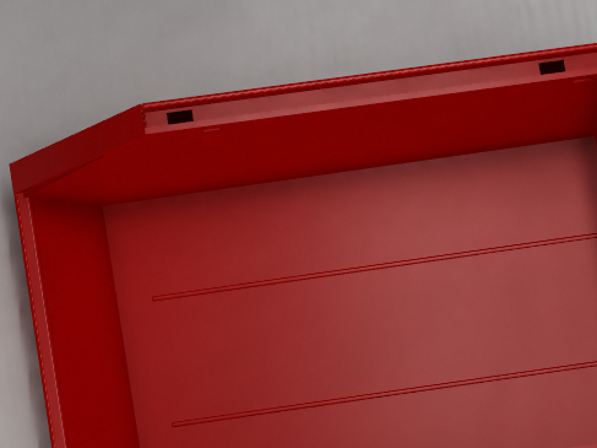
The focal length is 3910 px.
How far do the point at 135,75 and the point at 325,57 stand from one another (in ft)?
0.187

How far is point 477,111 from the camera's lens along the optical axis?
1.114 m

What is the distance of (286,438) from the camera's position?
1143mm

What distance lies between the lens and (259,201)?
3.798 ft

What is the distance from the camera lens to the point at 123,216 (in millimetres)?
1156

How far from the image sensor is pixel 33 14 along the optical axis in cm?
117.1

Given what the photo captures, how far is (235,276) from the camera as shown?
1153 millimetres

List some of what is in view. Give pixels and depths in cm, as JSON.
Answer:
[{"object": "red bin", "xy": [343, 252], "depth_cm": 115.5}]

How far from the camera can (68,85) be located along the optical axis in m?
1.167

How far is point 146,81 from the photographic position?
1.168 m

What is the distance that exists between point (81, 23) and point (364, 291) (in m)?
0.118

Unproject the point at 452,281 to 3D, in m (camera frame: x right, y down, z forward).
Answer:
(0.046, 0.017, 1.154)

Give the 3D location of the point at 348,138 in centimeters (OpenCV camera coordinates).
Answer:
(1.4, -2.5, 112.2)
